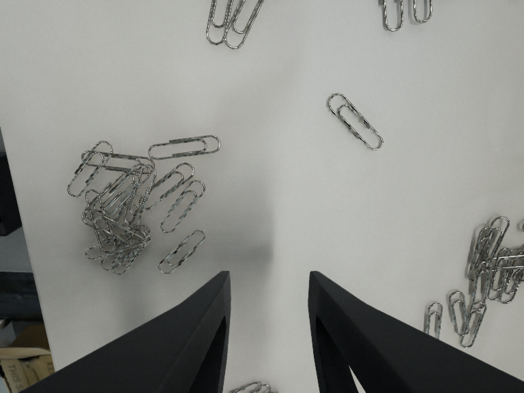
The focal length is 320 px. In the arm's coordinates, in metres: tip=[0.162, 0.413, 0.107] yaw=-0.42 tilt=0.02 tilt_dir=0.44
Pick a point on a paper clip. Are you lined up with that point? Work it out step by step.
Paper clip: pixel (356, 114)
Where the gripper would land: (266, 239)
Error right in the image ≈ 0.033 m
Error up in the image ≈ 0.053 m
Image right, in the arm's axes = (cos(yaw), sin(yaw)) = (cos(-0.42), sin(-0.42)) = (0.913, -0.408)
Image up, in the arm's axes = (-sin(yaw), cos(yaw)) = (0.408, 0.913)
Move = error right × image right + error up × image up = 0.033 × (0.913, -0.408) + 0.053 × (0.408, 0.913) = (0.052, 0.035) m
Target = tip + move = (0.162, 0.413) + (0.052, 0.035) = (0.214, 0.448) m
Length of the move = √(0.052² + 0.035²) = 0.063 m
Lined up (within 0.02 m)? 0.063 ≥ 0.02, so no
